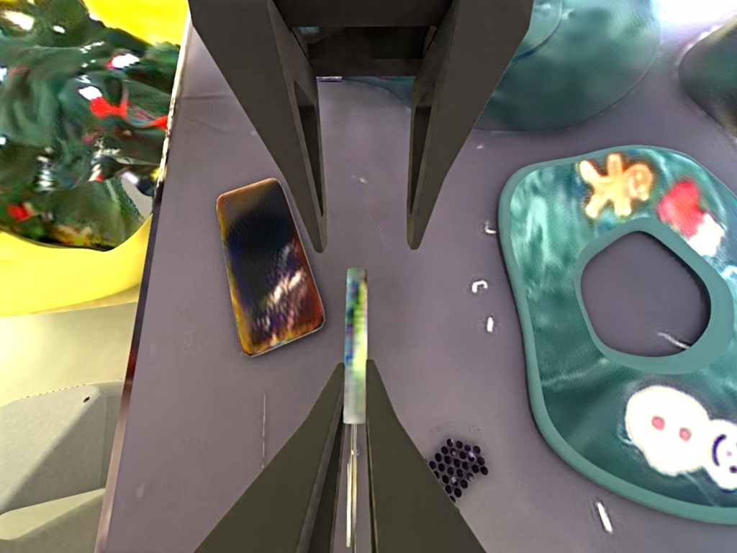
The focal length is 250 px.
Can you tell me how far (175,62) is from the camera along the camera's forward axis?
848mm

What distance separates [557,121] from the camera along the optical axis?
0.933 feet

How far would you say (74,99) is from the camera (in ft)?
2.20

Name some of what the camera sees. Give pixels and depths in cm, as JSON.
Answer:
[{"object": "black phone", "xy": [275, 314], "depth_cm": 21.6}]

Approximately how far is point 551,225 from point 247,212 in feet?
0.95

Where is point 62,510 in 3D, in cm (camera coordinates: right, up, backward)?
(-35.9, -27.4, -29.7)

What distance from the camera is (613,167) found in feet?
0.84

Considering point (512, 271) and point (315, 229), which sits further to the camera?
point (512, 271)

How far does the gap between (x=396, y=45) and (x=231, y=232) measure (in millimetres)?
204

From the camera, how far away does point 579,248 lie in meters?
0.23

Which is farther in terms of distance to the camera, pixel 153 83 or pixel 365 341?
pixel 153 83

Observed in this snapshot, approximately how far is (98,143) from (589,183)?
3.453 feet

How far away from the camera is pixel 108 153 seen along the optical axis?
649 millimetres

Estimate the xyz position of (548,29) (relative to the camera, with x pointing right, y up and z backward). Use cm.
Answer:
(20.9, 28.6, -29.3)

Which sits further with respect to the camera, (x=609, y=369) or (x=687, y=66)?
(x=687, y=66)

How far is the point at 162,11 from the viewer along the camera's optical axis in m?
0.78

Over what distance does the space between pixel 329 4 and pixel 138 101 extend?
1027 millimetres

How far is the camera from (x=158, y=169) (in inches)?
24.41
